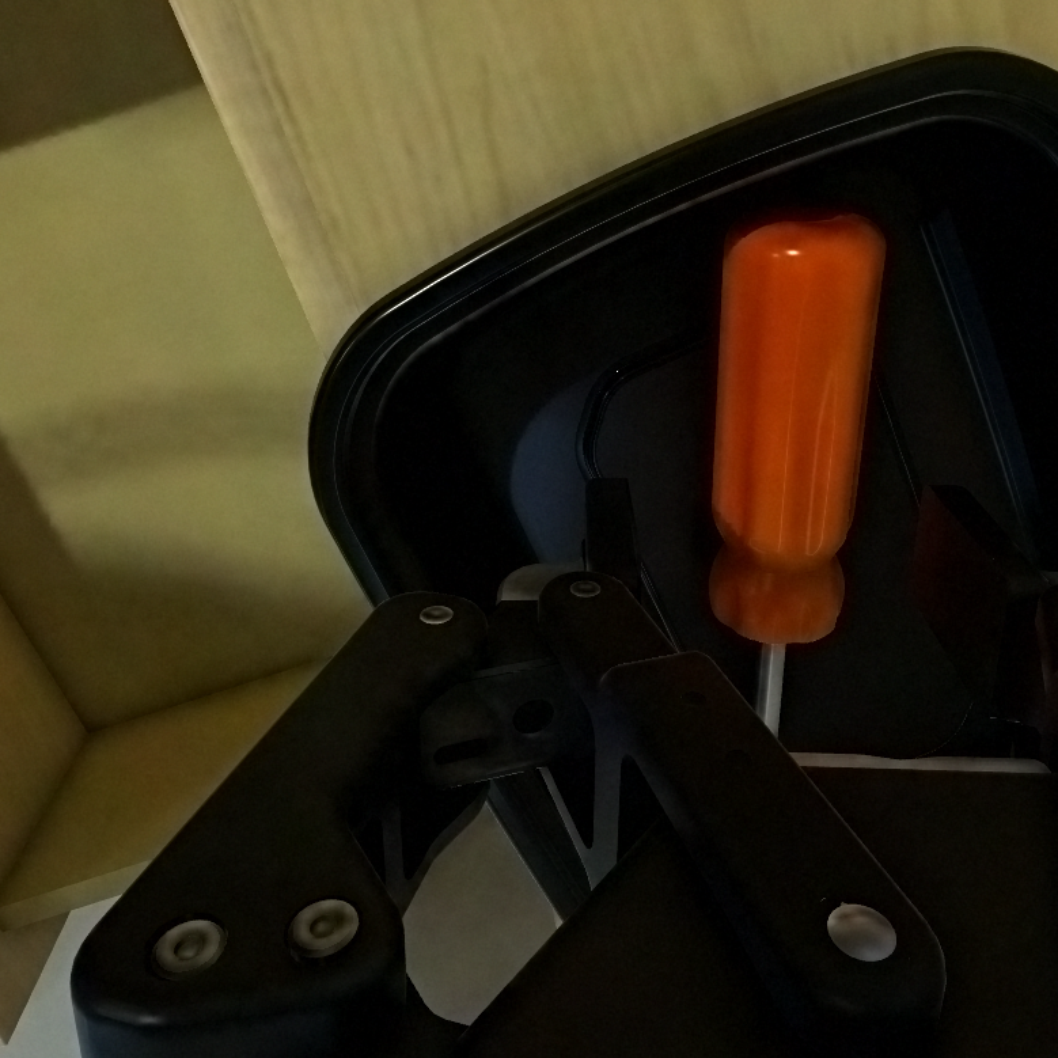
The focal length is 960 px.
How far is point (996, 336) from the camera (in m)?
0.204
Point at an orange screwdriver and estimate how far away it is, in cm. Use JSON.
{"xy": [796, 256], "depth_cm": 16.9}
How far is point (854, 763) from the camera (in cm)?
9.5
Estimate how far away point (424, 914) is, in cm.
44.5
